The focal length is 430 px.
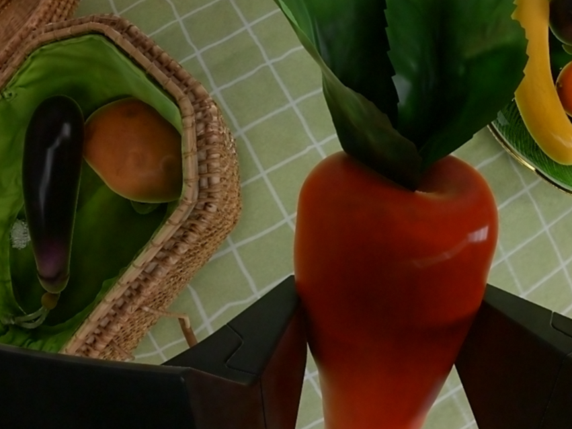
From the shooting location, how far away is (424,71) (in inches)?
2.90

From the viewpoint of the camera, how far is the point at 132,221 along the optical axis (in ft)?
1.060

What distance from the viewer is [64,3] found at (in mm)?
259

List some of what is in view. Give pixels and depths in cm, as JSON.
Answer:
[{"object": "red carrot", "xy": [411, 30], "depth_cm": 7.1}, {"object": "purple eggplant", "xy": [44, 152], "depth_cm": 24.5}]

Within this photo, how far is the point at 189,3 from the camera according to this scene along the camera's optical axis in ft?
1.106

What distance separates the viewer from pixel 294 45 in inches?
13.11

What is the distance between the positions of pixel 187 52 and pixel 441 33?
11.72 inches

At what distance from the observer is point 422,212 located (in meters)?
0.066

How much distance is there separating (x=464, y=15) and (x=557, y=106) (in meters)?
0.284

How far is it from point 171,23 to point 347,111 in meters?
0.321

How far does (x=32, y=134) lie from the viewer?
9.56 inches

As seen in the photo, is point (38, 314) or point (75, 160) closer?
point (75, 160)

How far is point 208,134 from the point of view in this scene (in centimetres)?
21.6

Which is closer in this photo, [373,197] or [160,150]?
[373,197]

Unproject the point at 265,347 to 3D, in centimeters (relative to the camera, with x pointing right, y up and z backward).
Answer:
(-0.3, -2.0, -6.3)

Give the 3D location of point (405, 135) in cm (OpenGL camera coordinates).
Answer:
(2.2, 1.4, -7.5)

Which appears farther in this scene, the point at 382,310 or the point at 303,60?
the point at 303,60
